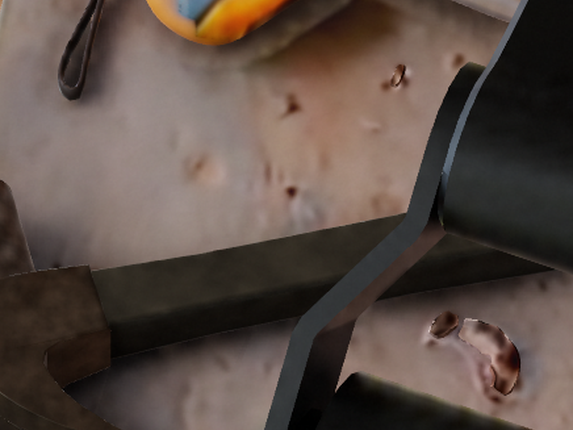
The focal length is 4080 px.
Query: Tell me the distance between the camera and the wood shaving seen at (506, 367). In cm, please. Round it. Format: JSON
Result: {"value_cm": 141}
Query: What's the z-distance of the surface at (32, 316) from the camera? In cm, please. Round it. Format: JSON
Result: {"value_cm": 139}
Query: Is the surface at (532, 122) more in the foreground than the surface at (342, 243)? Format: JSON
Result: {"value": true}
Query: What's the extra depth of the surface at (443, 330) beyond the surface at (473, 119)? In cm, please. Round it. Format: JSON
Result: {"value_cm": 55}
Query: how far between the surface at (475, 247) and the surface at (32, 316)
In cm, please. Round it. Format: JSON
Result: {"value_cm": 16}
